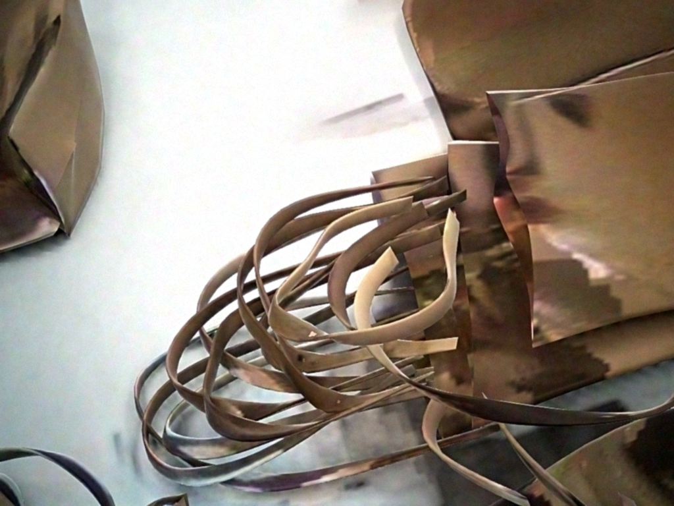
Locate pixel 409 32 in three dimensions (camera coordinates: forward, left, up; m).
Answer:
(1.893, -0.067, 0.206)

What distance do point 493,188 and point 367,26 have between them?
37.6 centimetres

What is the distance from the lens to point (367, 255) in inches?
60.12

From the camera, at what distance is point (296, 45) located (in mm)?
1955

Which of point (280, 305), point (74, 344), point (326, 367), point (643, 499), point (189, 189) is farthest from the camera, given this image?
point (189, 189)

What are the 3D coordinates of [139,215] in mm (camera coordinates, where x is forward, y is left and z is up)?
(1817, 177, 33)

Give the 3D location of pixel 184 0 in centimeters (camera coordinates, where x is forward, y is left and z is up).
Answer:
(207.4, 15.6, 25.8)

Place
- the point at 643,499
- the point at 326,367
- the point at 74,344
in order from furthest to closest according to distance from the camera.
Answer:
the point at 74,344 > the point at 326,367 > the point at 643,499

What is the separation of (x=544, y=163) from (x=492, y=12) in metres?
0.321

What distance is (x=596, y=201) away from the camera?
5.009ft

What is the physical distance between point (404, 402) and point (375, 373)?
102mm

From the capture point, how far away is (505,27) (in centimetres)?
184.3

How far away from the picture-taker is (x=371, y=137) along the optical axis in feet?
5.944

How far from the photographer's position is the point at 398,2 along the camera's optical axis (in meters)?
1.963

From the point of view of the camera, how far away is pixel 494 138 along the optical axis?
1.725 metres

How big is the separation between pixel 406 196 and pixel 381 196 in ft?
0.457

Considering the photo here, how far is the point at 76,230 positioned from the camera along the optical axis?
5.992ft

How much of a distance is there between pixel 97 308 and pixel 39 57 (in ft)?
0.809

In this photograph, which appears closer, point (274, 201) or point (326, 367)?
point (326, 367)

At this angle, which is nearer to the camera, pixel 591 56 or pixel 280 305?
pixel 280 305

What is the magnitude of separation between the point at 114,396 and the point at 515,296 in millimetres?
352

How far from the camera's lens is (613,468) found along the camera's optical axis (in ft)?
4.431

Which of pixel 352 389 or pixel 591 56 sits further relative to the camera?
pixel 591 56
